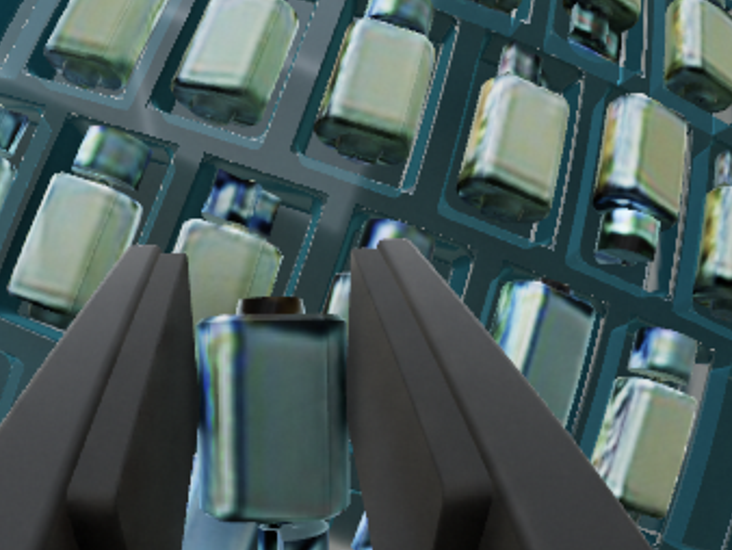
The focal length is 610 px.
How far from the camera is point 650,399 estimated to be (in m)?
0.112

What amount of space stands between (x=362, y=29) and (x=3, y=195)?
82mm

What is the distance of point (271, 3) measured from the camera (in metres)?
0.116

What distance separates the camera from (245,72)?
11.2 centimetres

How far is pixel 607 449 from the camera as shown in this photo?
0.374 feet

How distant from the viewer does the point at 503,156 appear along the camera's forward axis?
116 mm

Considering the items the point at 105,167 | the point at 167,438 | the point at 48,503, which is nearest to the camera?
the point at 48,503

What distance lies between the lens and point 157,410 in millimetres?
45

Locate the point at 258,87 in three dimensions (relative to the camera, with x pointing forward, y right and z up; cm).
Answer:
(11.4, -2.0, 3.7)

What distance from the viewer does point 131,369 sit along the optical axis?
0.043m

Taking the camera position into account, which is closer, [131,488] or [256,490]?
[131,488]

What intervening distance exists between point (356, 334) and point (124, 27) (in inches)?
3.43

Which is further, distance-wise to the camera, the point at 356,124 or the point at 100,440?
the point at 356,124

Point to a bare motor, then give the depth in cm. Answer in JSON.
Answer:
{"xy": [252, 453], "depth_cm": 6.9}

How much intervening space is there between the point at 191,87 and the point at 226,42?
1.2 cm

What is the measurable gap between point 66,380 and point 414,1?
110mm

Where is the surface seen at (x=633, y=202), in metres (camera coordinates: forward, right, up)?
(0.122, 0.057, 0.015)

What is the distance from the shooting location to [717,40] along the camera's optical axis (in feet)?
0.434
